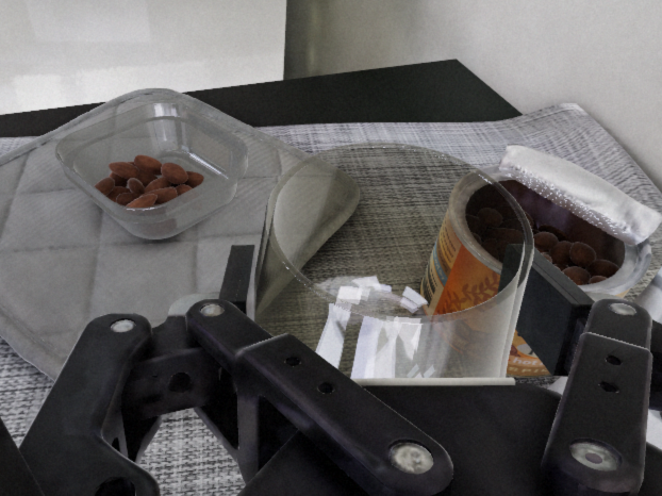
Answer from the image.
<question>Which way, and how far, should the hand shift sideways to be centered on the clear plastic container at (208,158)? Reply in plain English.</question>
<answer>75 mm left.</answer>
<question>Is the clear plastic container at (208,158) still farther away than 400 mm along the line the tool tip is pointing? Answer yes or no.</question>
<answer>No.</answer>
